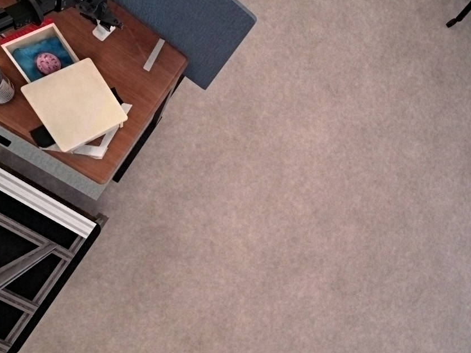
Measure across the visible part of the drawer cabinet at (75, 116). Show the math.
Real span ~ 15.3 cm
Opposite edges: (56, 71), (87, 142)
Span in pixels = sqrt((87 - 56)**2 + (142 - 71)**2) = 77 px
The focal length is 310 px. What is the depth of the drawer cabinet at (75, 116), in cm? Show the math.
Depth = focal length * real span / span in pixels = 310 * 15.3 / 77 = 61.6 cm
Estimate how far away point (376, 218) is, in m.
1.824
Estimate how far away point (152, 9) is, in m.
0.726
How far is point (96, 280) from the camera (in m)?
1.339
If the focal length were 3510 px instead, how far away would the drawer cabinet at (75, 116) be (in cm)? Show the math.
Depth = focal length * real span / span in pixels = 3510 * 15.3 / 77 = 697.4 cm
